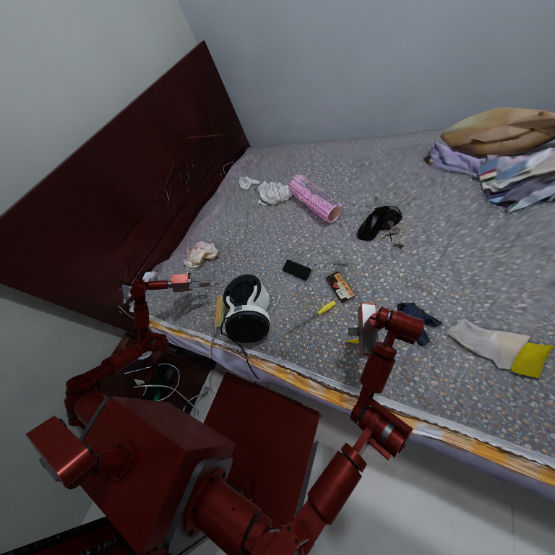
**Question:** Any idea how far the off-white cloth at pixel (510, 347) is from the tan cushion at pixel (478, 130) in centimetres? Answer in JSON.
**Answer:** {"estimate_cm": 101.7}

**Question:** which is nearer, the white crumpled cloth at pixel (276, 196) or the spot at pixel (282, 538)
Answer in JSON.
**Answer:** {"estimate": "spot at pixel (282, 538)"}

**Question:** Figure out the depth difference between the tan cushion at pixel (478, 130) and the closer off-white cloth at pixel (510, 347)
Report lengths in centimetres. Answer in JSON.
**Answer:** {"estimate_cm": 35.0}

**Question:** From where this photo was taken, how far away is the pink foam roller at pixel (306, 194) in centimetres? Answer in JSON.
**Answer:** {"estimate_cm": 129.7}

